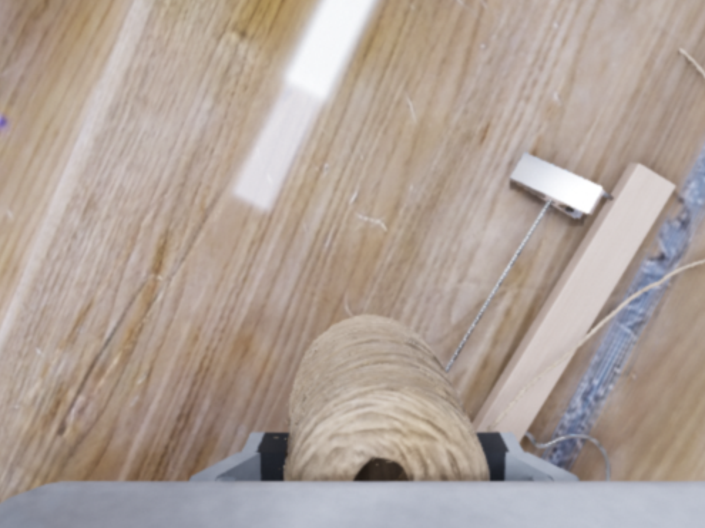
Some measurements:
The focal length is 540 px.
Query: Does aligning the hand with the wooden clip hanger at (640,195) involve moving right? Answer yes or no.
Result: yes
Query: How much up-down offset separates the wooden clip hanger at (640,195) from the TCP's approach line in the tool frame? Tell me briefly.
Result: 8.9 centimeters up in the tool frame.
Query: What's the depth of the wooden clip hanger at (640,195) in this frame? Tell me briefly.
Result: Approximately 31.8 centimeters.
